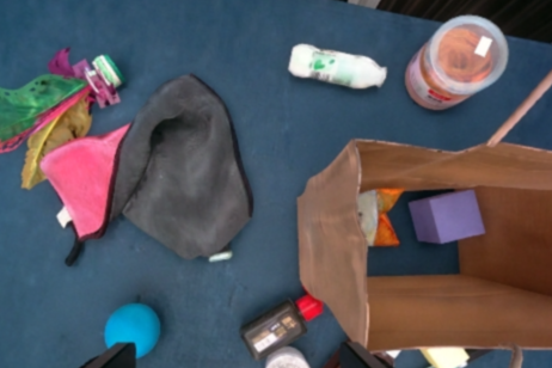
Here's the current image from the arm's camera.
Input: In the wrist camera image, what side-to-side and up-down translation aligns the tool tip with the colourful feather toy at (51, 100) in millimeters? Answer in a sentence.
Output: 232 mm to the left and 220 mm up should do it.
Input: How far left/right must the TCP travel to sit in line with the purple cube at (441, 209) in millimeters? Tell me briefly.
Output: Estimate: 217 mm to the right.
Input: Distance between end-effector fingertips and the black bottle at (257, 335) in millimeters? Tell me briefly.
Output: 251 mm.
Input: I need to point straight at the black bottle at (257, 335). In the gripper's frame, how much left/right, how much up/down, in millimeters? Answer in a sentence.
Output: To center the black bottle at (257, 335) on the tool axis, the gripper moves 17 mm to the right and 59 mm down.
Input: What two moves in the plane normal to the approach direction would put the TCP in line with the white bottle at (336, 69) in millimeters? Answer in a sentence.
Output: Correction is 111 mm to the right and 255 mm up.
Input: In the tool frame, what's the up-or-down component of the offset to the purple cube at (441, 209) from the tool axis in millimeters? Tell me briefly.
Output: Target offset 85 mm up.
